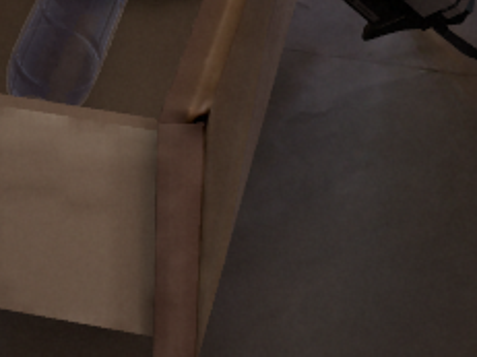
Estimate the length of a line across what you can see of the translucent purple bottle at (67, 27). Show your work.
Physical span ~ 6.4 cm
Edge pixels: (28, 12), (111, 44)
Span in the image = sqrt((111 - 28)**2 + (44 - 12)**2) = 89 px
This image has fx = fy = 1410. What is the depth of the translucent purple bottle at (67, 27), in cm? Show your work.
Distance = focal length * physical span / span in the image = 1410 * 6.4 / 89 = 101.4 cm
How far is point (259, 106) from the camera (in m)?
0.996
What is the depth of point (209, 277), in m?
0.856
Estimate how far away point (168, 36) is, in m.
1.103
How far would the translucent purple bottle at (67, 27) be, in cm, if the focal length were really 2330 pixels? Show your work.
Distance = focal length * physical span / span in the image = 2330 * 6.4 / 89 = 167.6 cm
